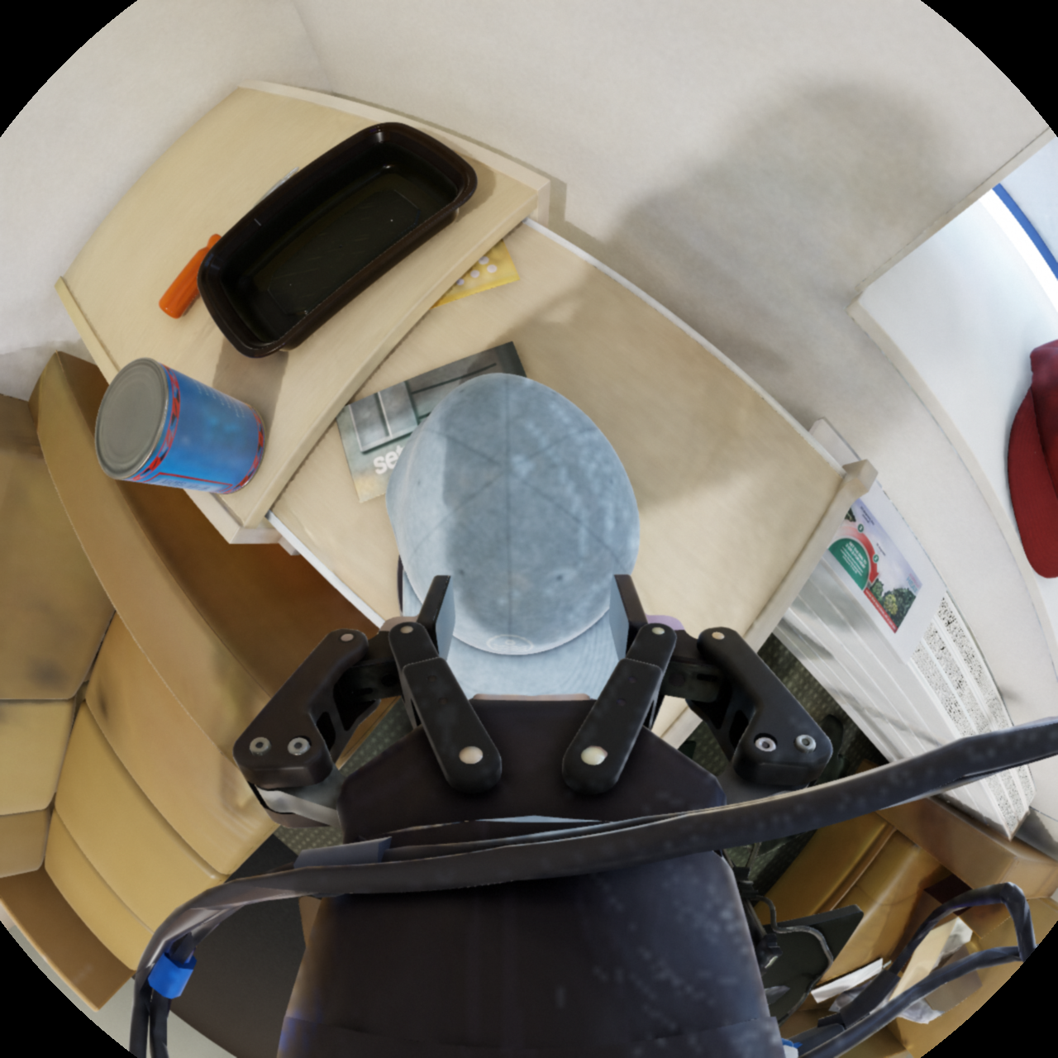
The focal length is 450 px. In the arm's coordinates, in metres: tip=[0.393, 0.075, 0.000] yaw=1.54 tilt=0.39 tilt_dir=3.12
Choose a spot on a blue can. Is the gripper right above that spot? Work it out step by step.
Blue can: at (208, 433)
Going straight down, the gripper lands at: (531, 581)
Offset right in the image ≈ -0.203 m
Offset up in the image ≈ 0.088 m
Image right, in the arm's axes = (cos(yaw), sin(yaw)) = (cos(1.54), sin(1.54)) = (0.031, 1.000)
Image up, in the arm's axes = (-sin(yaw), cos(yaw)) = (-1.000, 0.031)
Move = offset right * image right + offset up * image up = -0.203 * (0.031, 1.000) + 0.088 * (-1.000, 0.031) = (-0.094, -0.200) m
Goal = tip + move = (0.393, 0.075) + (-0.094, -0.200) = (0.299, -0.125) m
Length of the move = sqrt((-0.094)^2 + (-0.200)^2) = 0.221 m
Lined up (within 0.02 m)? 0.221 >= 0.02, so no
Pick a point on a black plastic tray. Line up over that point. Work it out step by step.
Black plastic tray: at (247, 289)
Going straight down, the gripper lands at: (531, 581)
Offset right in the image ≈ -0.246 m
Offset up in the image ≈ 0.239 m
Image right, in the arm's axes = (cos(yaw), sin(yaw)) = (cos(1.54), sin(1.54)) = (0.031, 1.000)
Image up, in the arm's axes = (-sin(yaw), cos(yaw)) = (-1.000, 0.031)
Move = offset right * image right + offset up * image up = -0.246 * (0.031, 1.000) + 0.239 * (-1.000, 0.031) = (-0.247, -0.239) m
Goal = tip + move = (0.393, 0.075) + (-0.247, -0.239) = (0.146, -0.164) m
Length of the move = sqrt((-0.247)^2 + (-0.239)^2) = 0.344 m
Already lined up (within 0.02 m)? 0.344 >= 0.02, so no
